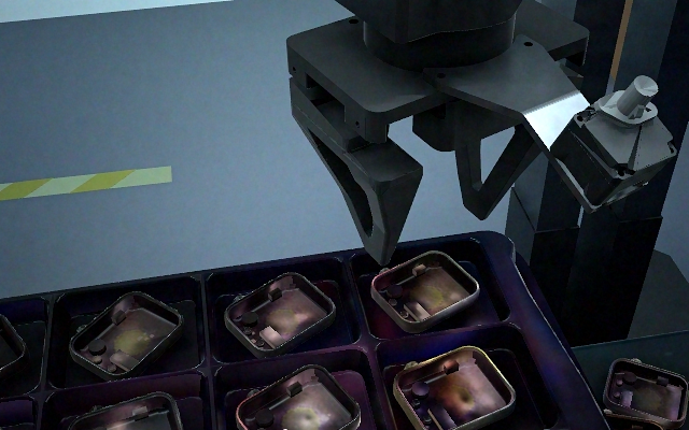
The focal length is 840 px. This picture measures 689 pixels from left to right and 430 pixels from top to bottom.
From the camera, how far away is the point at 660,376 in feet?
1.631

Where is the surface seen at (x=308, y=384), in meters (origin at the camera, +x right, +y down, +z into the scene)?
(-0.016, 0.074, 0.369)

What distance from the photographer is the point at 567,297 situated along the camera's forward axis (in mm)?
1076

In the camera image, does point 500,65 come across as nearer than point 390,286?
Yes

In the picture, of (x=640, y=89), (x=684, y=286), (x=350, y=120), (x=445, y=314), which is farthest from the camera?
(x=684, y=286)

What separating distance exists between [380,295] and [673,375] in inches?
8.16

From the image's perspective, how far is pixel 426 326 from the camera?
389 mm

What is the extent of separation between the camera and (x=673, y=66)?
30.88 inches

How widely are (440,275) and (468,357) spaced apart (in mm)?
56

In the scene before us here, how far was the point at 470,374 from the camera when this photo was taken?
1.223 feet

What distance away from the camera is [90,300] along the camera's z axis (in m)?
0.403

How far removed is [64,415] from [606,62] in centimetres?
59.0

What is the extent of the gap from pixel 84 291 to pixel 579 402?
230mm

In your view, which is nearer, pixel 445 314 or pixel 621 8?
pixel 445 314

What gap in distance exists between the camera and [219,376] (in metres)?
0.362

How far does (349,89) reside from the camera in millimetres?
295

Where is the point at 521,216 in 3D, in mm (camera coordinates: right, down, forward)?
(195, 2, 928)

